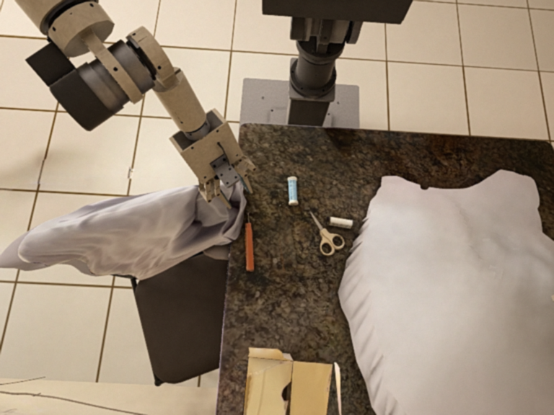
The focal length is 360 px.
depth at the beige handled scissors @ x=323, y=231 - 0.773 meters.
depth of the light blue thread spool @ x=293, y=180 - 0.788 meters.
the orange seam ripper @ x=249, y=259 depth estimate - 0.751 meters.
